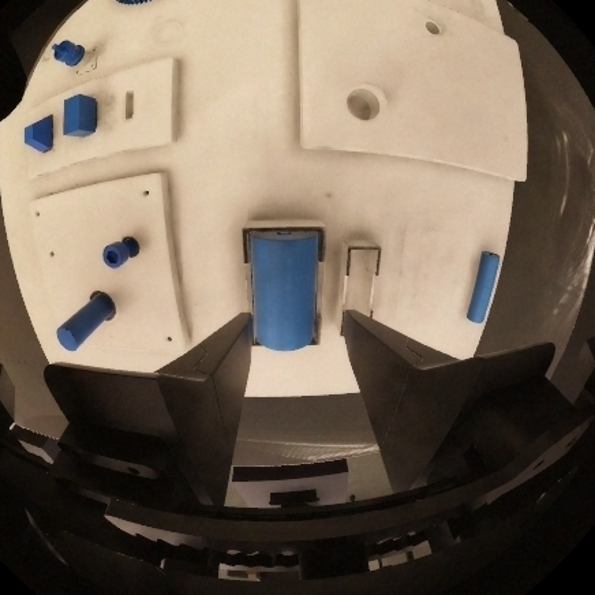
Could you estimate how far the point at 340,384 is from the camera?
19.4cm

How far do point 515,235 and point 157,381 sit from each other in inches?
9.24

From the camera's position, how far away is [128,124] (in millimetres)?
102

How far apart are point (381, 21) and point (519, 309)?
9.58 inches

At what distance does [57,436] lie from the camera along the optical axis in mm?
240

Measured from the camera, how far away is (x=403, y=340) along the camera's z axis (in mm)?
77

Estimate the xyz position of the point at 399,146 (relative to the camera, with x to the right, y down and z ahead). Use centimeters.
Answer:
(5.2, -7.4, 11.5)

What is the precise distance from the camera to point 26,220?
12.0 cm

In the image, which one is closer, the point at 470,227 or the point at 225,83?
the point at 225,83

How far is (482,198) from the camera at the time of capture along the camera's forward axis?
14.1cm

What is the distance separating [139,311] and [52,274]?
0.248 ft

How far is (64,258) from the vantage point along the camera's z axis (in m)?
0.128

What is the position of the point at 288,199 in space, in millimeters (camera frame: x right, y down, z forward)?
(-4, -51, 136)

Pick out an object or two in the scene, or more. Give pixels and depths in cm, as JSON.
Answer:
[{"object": "large blue cylinder", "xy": [291, 328], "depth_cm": 13.2}, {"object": "thin blue cylinder", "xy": [482, 276], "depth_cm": 15.4}, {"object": "small blue block", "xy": [40, 133], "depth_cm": 8.4}]

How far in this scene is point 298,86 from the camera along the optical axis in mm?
110

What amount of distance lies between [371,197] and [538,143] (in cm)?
16.3

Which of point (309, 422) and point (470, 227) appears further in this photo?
point (309, 422)

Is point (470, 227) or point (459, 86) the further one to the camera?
point (470, 227)
